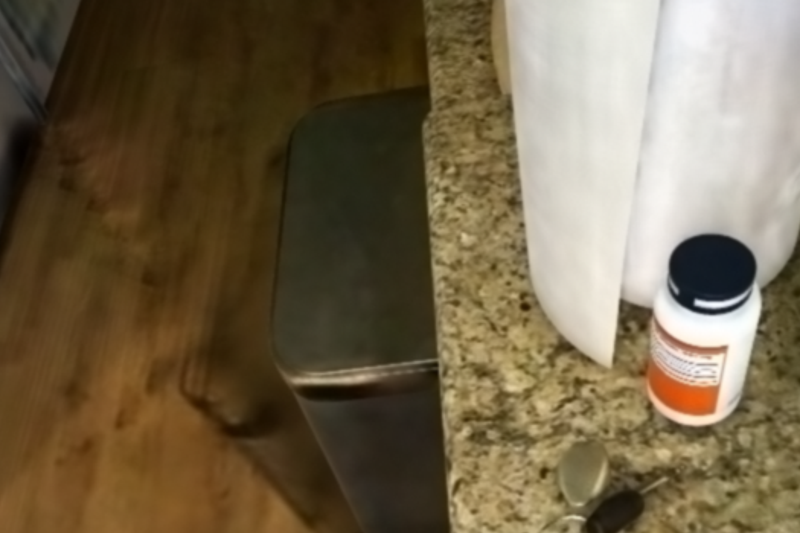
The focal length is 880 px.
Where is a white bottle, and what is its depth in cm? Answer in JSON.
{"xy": [680, 370], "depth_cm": 43.7}
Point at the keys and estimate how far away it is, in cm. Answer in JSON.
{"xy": [628, 507], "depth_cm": 44.4}
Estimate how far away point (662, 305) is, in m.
0.421
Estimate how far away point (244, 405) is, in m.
1.743
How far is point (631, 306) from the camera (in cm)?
52.8
